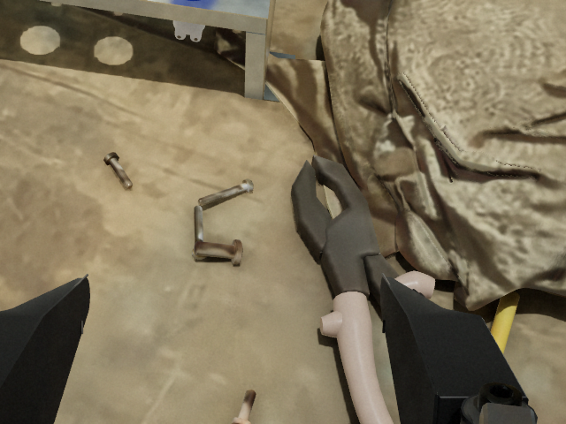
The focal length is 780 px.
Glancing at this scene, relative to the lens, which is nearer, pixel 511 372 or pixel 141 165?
pixel 511 372

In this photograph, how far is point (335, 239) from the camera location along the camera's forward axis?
38.9cm

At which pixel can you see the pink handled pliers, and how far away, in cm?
[348,235], 39.1 cm

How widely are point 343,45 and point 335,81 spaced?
0.021 m

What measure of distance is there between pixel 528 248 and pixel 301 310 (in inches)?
4.38

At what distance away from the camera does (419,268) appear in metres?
0.393

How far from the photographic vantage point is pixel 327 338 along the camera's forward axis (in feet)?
1.233

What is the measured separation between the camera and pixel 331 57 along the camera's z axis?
44.7cm

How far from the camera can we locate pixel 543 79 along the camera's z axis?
15.30 inches

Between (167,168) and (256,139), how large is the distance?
0.053 meters

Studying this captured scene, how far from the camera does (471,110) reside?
38.8 cm

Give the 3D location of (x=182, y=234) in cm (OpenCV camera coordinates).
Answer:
(-5.1, 1.1, 39.5)

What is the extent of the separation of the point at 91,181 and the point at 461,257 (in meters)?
0.191

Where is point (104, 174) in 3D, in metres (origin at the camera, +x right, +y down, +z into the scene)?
(-0.093, -0.020, 0.407)

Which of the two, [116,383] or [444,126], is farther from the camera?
[444,126]

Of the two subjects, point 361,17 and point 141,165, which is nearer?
point 141,165

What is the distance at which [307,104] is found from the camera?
0.445 m

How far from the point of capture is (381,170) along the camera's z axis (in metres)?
0.415
